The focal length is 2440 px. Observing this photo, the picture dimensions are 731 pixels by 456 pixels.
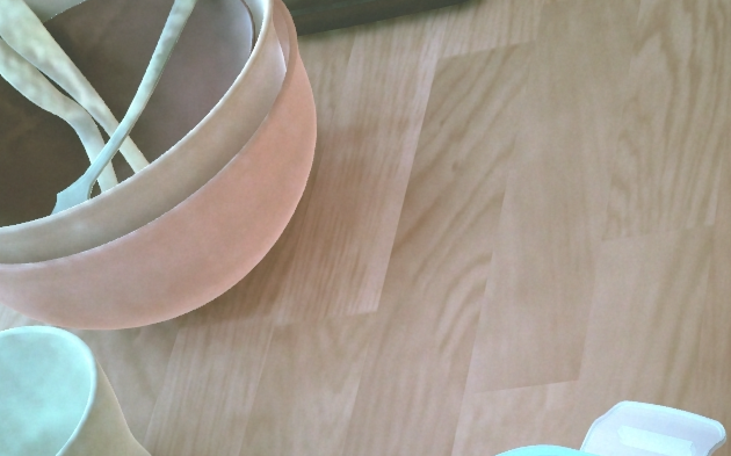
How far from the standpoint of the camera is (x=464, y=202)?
1095mm

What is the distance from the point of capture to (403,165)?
1131 millimetres

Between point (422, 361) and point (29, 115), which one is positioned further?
point (29, 115)

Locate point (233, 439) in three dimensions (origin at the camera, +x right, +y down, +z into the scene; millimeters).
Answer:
(-56, 90, 1045)

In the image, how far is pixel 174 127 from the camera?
1157 millimetres

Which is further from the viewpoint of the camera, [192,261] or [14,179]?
[14,179]

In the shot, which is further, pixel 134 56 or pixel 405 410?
pixel 134 56

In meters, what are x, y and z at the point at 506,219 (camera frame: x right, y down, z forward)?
(0.062, -0.004, 1.076)

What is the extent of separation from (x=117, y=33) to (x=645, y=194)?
0.269 m

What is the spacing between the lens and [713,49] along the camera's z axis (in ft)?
3.615

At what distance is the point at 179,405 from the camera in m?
1.075

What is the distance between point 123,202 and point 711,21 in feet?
0.952

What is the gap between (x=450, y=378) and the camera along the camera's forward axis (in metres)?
1.019

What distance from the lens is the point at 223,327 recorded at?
1100mm

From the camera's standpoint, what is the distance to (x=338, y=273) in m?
1.095

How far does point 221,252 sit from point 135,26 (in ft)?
0.505

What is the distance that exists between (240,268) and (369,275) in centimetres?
5.9
